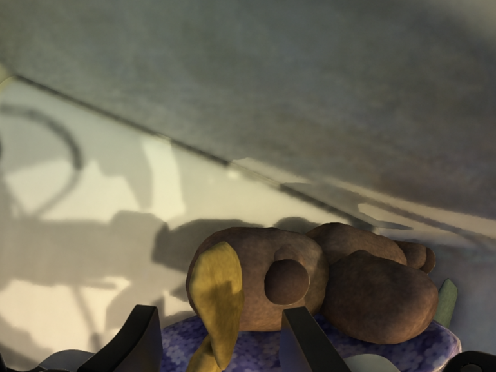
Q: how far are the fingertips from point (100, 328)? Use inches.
Roughly 4.2 in
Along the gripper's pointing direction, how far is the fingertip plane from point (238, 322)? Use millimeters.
Roughly 10 mm
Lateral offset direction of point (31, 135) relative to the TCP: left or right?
Left
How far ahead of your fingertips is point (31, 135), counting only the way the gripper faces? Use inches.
Roughly 1.4 in
